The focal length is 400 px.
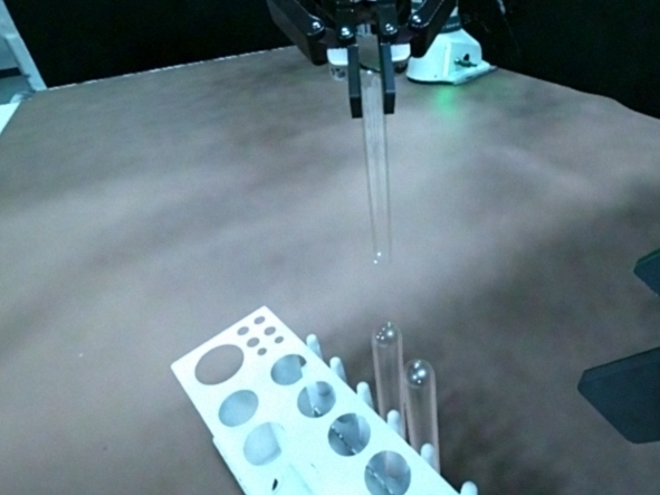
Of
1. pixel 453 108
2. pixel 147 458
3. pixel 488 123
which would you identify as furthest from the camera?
pixel 453 108

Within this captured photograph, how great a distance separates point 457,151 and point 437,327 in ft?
1.294

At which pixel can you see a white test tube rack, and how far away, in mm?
(248, 426), 240 mm

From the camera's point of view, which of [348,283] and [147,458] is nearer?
[147,458]

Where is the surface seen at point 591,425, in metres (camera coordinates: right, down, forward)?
(0.202, 0.134, 0.297)

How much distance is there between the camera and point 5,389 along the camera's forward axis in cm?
41.8

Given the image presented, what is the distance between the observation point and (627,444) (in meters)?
0.283

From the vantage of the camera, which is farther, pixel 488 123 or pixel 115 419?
pixel 488 123

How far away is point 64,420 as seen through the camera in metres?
0.381

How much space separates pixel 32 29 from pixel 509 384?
1553 mm

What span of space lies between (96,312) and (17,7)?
121.3cm

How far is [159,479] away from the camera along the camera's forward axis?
1.075 feet

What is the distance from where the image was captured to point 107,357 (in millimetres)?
429

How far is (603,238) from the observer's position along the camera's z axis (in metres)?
0.451

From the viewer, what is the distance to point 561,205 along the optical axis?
0.514m

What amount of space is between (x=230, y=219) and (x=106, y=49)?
3.604 ft

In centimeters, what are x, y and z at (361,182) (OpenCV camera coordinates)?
(5.5, -10.6, 63.0)

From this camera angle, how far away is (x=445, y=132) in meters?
0.741
